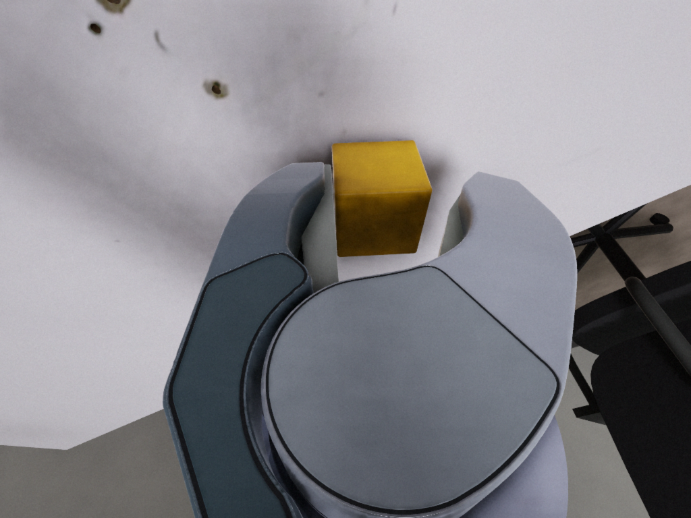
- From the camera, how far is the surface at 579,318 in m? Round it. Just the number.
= 0.99
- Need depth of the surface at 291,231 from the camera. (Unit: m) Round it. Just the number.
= 0.09
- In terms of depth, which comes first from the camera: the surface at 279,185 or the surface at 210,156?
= surface at 279,185
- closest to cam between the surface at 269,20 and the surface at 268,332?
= surface at 268,332
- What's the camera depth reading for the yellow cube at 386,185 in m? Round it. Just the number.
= 0.13
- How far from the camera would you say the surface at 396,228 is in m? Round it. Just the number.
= 0.15
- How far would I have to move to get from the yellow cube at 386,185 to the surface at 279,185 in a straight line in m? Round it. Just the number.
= 0.05
